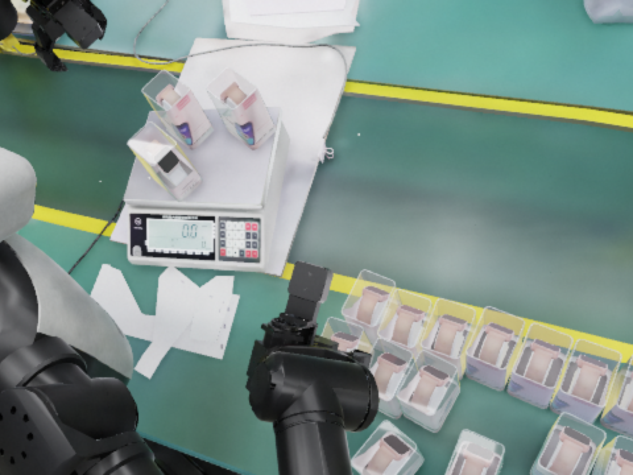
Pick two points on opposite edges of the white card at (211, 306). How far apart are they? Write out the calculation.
Physical size ≈ 13.0 cm
Opposite edges: (205, 340), (218, 276)
Apparent size = sqrt((218 - 205)^2 + (340 - 276)^2) = 65 px
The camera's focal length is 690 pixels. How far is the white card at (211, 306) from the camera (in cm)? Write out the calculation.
Distance = focal length * physical size / apparent size = 690 * 13.0 / 65 = 138.0 cm
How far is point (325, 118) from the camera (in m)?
1.440
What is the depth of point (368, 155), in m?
1.405
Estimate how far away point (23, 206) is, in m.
0.715
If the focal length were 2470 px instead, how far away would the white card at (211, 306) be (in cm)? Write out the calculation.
Distance = focal length * physical size / apparent size = 2470 * 13.0 / 65 = 494.0 cm
